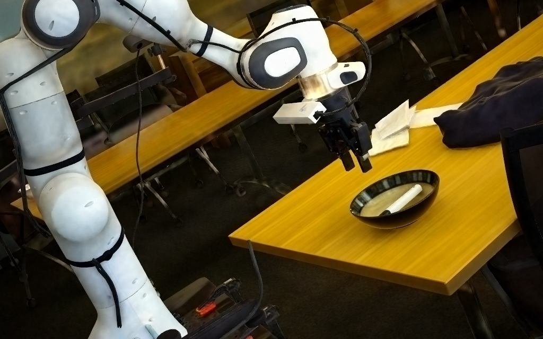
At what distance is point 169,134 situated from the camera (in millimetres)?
3343

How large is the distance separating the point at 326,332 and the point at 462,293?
37.59 inches

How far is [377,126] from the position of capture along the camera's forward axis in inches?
82.75

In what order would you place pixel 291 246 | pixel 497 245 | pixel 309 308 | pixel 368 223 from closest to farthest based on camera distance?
pixel 497 245 < pixel 368 223 < pixel 291 246 < pixel 309 308

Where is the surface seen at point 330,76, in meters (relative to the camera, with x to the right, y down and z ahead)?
(0.111, -0.178, 1.360)

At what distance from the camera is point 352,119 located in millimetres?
1399

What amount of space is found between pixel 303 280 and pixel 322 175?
1.217 m

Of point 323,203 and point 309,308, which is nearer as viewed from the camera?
point 323,203

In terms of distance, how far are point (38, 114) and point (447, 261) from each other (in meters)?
0.764

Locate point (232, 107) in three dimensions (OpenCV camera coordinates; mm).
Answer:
(-179, -284, 3288)

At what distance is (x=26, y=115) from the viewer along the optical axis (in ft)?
3.910

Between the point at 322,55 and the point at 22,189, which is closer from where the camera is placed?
the point at 22,189

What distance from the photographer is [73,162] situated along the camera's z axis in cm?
129.0

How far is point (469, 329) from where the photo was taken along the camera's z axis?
233.3cm

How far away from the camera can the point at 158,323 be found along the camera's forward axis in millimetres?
1324

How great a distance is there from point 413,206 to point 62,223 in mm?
679

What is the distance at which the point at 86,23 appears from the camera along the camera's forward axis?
3.815 ft
